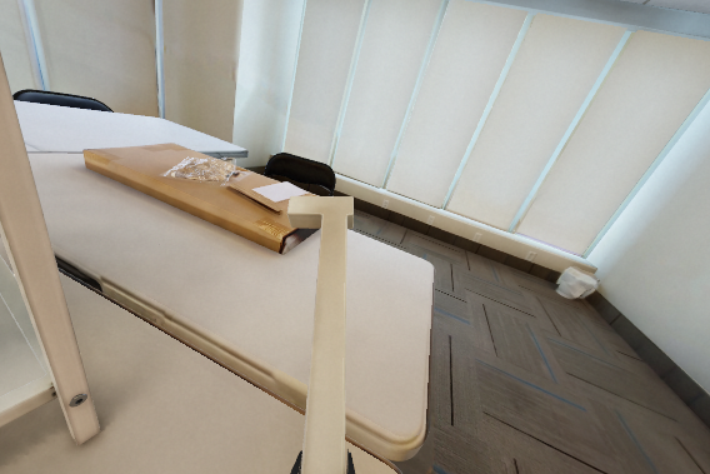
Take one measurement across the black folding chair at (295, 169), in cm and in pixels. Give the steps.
Real size: about 44.2 cm
Edge pixels: (267, 161), (336, 182)
Size in pixels = sqrt((336 - 267)^2 + (182 - 161)^2) = 72 px
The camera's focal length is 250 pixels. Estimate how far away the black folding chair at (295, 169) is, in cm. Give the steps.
Depth = focal length * real size / size in pixels = 250 * 44.2 / 72 = 153.5 cm
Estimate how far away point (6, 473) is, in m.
0.207
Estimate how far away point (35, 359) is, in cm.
22.3
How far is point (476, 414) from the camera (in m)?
1.223
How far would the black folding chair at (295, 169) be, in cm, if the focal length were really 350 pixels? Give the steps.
Depth = focal length * real size / size in pixels = 350 * 44.2 / 72 = 214.9 cm
